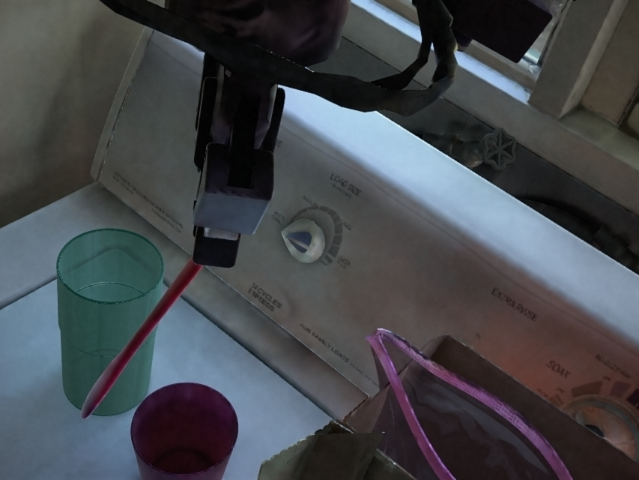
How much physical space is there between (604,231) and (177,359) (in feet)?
1.43

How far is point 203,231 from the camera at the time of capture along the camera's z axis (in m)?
0.42

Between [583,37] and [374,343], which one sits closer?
[374,343]

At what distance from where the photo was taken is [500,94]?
2.798ft

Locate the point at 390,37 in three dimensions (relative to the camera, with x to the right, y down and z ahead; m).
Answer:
(0.077, -0.220, 0.911)

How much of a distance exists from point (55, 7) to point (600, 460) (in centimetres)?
62.5

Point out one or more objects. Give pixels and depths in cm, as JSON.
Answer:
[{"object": "purple cup", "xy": [195, 447], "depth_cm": 66.8}, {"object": "red utensil", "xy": [110, 377], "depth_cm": 47.9}, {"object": "washer knob", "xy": [307, 247], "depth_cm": 73.1}]

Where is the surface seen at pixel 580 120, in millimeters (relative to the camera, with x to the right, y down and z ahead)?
(261, -119, 837)

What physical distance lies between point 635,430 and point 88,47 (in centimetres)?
63.0

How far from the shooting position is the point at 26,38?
2.604ft

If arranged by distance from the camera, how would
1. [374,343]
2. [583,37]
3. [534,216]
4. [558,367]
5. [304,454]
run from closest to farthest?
[304,454] → [374,343] → [558,367] → [534,216] → [583,37]

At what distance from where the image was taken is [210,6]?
31.5 cm

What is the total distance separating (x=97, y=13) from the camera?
84.7 cm

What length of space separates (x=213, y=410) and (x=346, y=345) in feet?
0.50

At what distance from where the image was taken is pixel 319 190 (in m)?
0.73

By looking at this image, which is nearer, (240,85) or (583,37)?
(240,85)

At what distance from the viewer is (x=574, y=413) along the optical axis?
0.63m

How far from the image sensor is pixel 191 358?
2.440 ft
